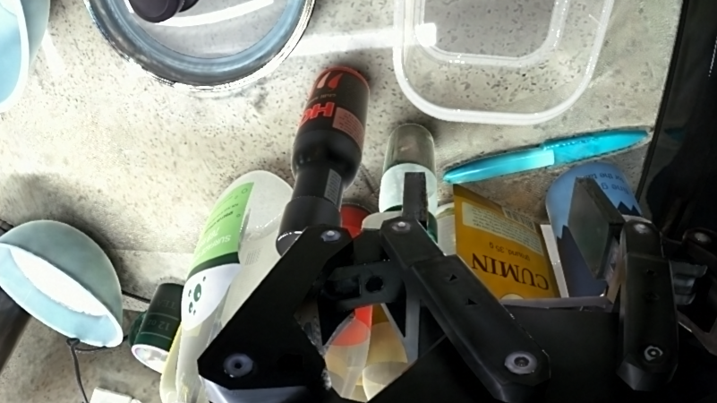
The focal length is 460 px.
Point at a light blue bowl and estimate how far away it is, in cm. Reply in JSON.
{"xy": [96, 330], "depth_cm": 49.9}
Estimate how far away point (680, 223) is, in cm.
39.3
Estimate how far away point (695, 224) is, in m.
0.397
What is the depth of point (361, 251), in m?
0.119
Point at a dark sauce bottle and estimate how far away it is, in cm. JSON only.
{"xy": [345, 114], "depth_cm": 29.8}
